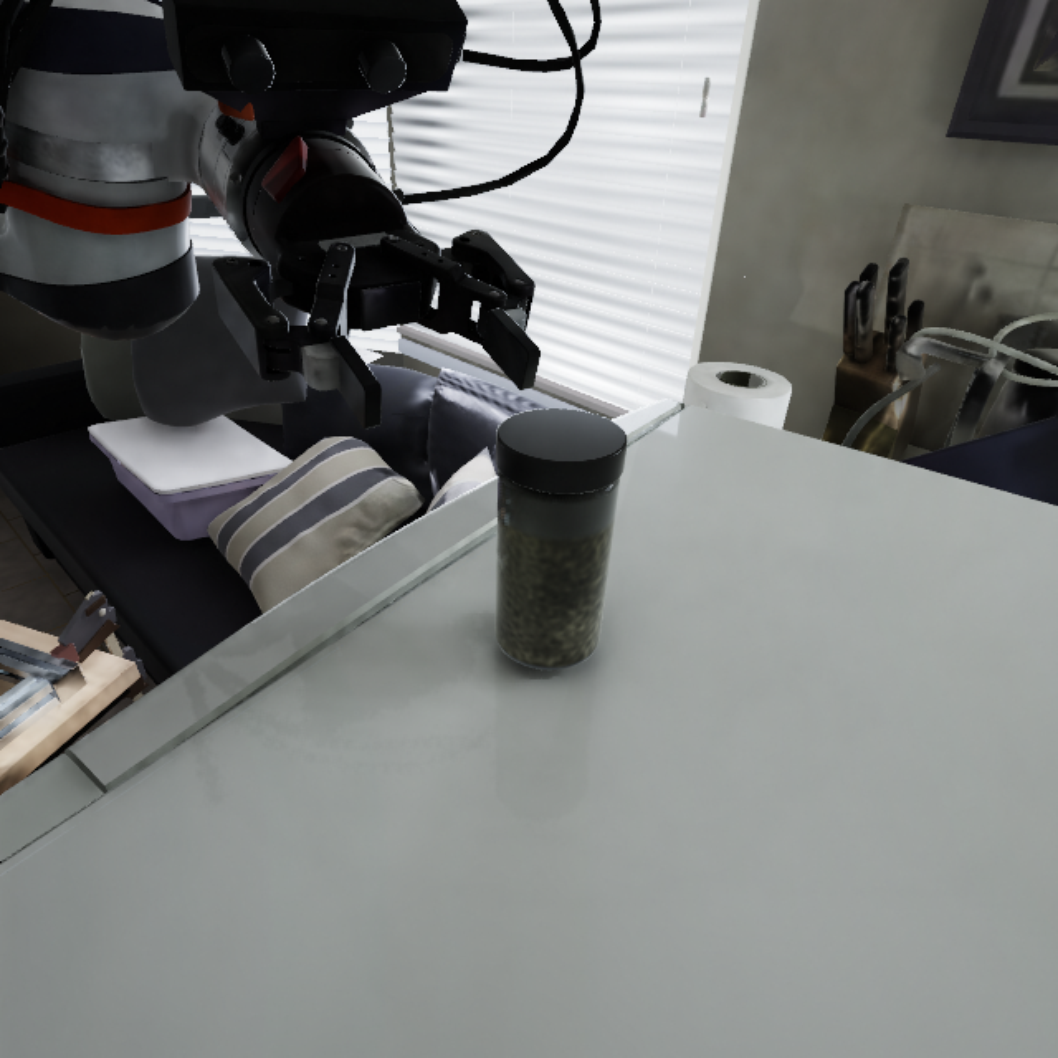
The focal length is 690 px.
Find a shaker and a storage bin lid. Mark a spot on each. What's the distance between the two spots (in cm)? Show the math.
Shaker: pixel (562, 569), depth ≈ 23.9 cm
Storage bin lid: pixel (154, 458), depth ≈ 171.1 cm
Offset in the image plane ≈ 95.9 cm
Depth offset = 171.1 − 23.9 = 147.2 cm
Distance = √(offset in the image plane² + depth offset²) = √(95.9² + 147.2²) = 175.7 cm
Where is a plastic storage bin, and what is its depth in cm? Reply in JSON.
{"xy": [189, 519], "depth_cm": 166.6}
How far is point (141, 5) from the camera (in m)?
0.364
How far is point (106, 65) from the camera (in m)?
0.338
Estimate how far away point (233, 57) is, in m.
0.289
